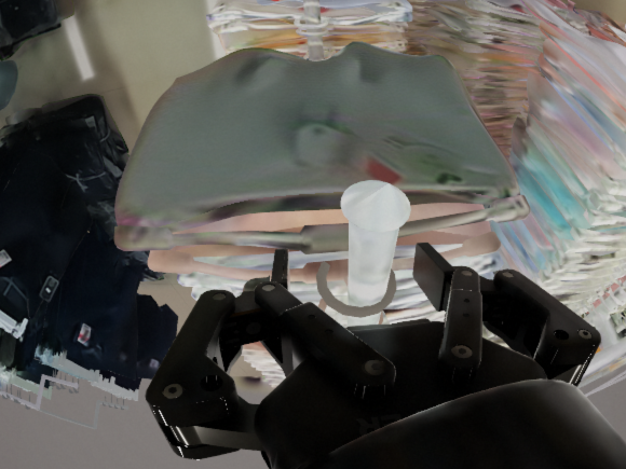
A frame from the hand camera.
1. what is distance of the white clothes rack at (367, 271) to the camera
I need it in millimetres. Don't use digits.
One hundred thirty-two millimetres.
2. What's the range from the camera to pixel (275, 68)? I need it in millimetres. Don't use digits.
Three hundred five millimetres.
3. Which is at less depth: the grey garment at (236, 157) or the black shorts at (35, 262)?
The grey garment.
